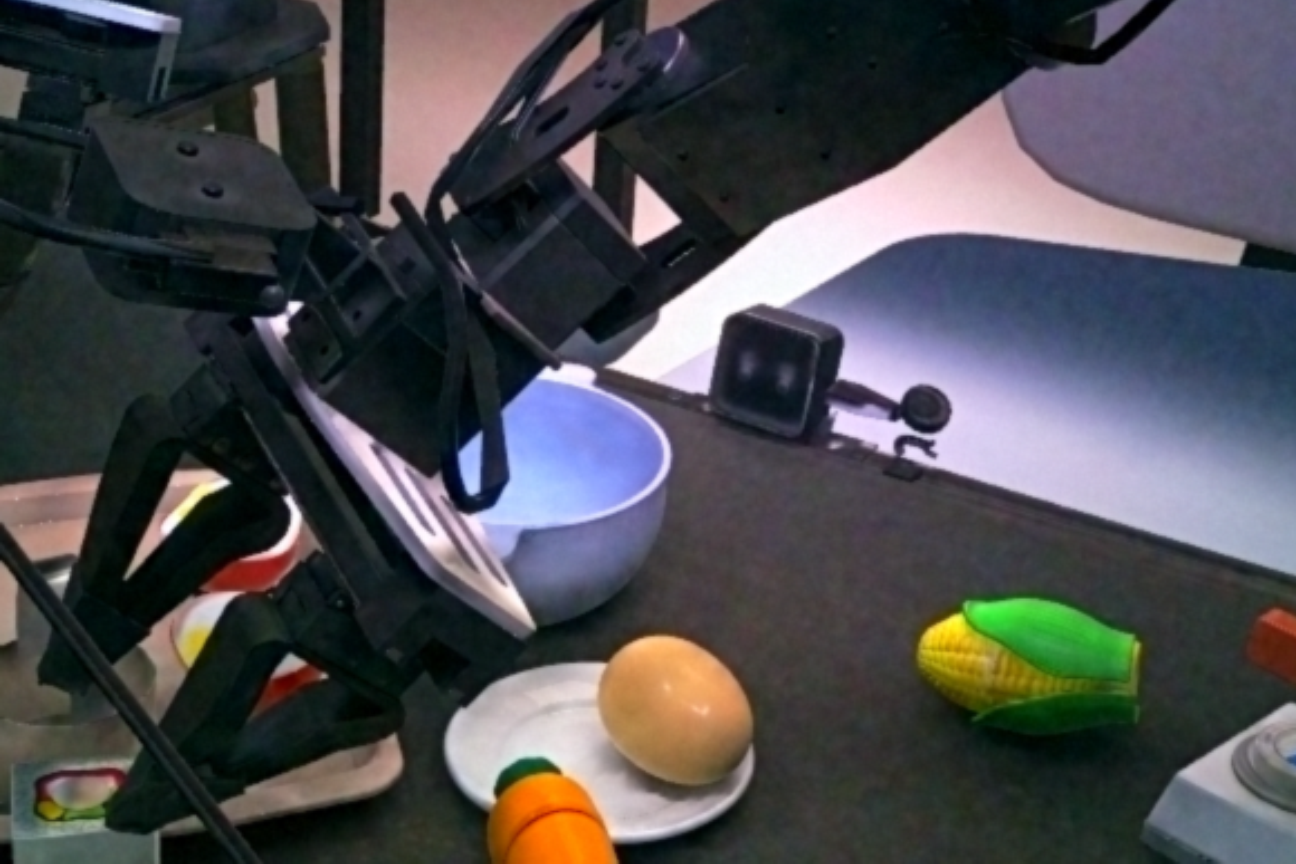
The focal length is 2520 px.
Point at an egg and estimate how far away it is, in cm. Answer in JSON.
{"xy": [678, 682], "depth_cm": 79.2}
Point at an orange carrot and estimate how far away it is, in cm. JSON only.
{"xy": [519, 789], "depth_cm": 74.7}
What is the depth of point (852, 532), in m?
0.978
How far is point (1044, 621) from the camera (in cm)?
84.0
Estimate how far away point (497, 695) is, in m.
0.839
